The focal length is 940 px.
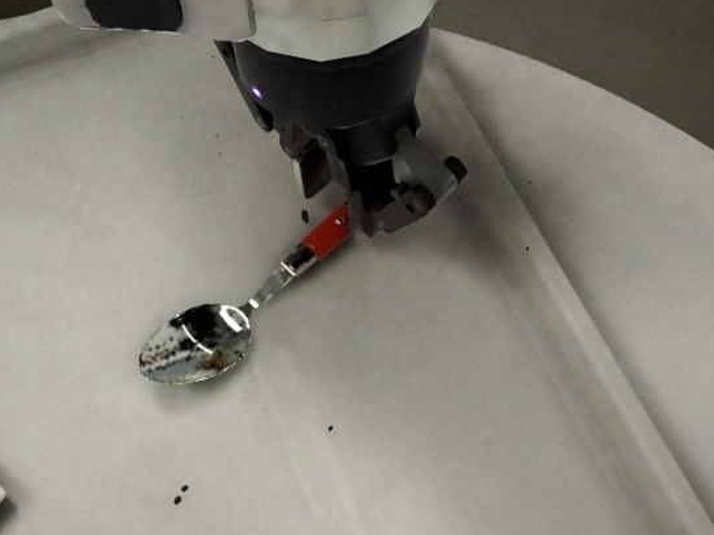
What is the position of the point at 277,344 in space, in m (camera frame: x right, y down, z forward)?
(-0.040, 0.038, 0.470)

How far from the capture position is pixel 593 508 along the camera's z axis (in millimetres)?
432

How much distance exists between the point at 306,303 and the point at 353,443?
7.7 centimetres

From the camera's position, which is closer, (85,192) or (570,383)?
(570,383)

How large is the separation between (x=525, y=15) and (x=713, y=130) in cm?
34.0

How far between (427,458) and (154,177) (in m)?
0.211

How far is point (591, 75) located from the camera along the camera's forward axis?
1423 mm

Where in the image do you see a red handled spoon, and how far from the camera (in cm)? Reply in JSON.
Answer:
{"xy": [193, 338], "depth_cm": 46.6}

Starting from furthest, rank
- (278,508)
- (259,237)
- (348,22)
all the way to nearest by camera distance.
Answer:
(259,237), (278,508), (348,22)

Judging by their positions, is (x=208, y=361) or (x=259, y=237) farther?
(x=259, y=237)

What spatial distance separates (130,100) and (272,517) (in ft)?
0.818

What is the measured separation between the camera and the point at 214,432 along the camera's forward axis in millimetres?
451

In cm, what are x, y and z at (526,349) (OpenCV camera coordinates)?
(8.5, 4.1, 46.6)

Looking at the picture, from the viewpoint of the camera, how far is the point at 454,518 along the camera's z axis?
432mm

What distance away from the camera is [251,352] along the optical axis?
46.8 centimetres

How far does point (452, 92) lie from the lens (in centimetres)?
50.5

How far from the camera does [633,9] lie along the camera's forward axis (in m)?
1.476

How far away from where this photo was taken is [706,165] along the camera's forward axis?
0.514 metres
